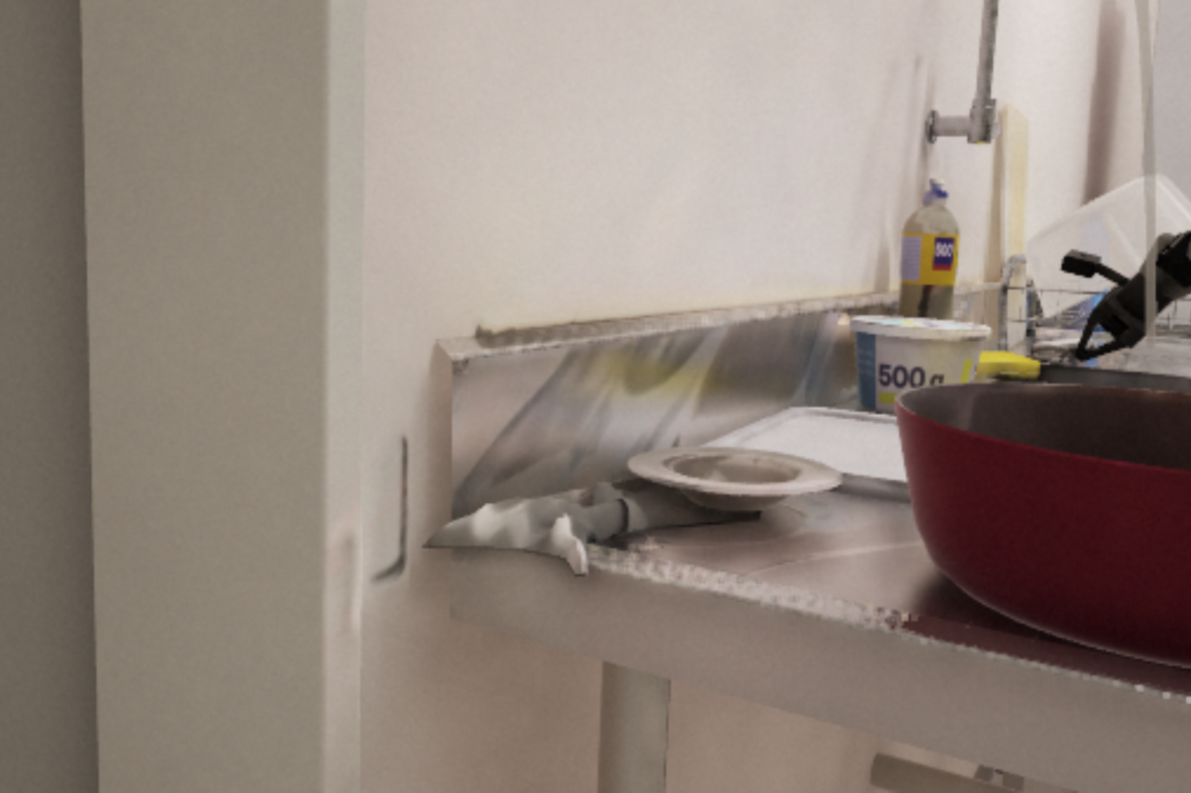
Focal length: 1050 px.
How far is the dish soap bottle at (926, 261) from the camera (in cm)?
106.8
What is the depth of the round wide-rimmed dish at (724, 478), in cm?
58.6
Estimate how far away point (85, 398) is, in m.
0.531
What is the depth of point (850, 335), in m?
1.020
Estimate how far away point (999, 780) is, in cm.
210.9
